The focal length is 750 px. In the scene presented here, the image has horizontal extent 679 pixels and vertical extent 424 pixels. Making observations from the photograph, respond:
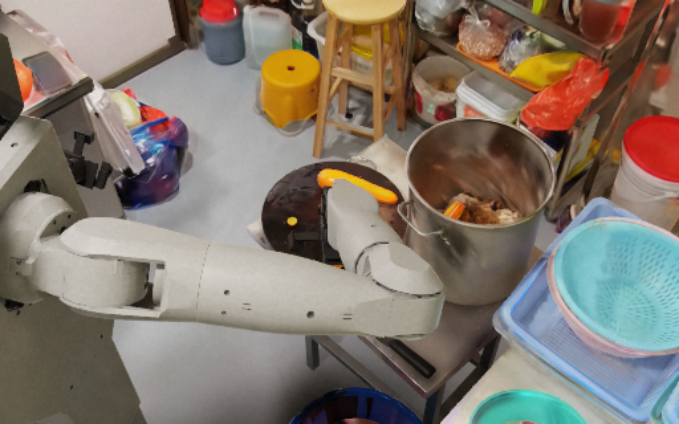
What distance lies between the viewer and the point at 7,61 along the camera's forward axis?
1.004 meters

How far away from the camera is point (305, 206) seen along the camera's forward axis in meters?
1.844

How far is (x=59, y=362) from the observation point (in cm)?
122.1

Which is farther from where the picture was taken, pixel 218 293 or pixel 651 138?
pixel 651 138

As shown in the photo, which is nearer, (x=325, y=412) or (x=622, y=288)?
(x=622, y=288)

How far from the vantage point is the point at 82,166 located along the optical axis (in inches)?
71.33

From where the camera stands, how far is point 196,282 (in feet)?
3.235

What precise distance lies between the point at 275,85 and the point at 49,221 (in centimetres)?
205.2

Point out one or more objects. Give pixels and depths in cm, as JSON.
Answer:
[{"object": "wooden bar stool", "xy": [362, 13], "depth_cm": 246.7}, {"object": "yellow plastic stool", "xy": [285, 73], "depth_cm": 302.0}, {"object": "steel stock pot", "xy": [496, 167], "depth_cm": 175.3}, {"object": "red plastic bag", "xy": [580, 92], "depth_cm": 227.4}]

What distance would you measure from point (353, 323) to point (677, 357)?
817 mm

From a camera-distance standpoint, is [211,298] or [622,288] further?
[622,288]

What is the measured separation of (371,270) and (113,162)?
63.26 inches

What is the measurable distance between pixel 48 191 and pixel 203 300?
297 mm

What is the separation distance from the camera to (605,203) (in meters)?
1.663

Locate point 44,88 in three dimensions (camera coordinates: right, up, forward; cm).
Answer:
(-82.3, 34.6, 209.8)

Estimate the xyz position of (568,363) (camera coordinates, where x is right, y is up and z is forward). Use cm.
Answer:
(42.8, -28.4, 140.5)

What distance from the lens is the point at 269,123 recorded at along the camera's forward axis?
313.6 centimetres

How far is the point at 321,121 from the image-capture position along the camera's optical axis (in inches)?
112.78
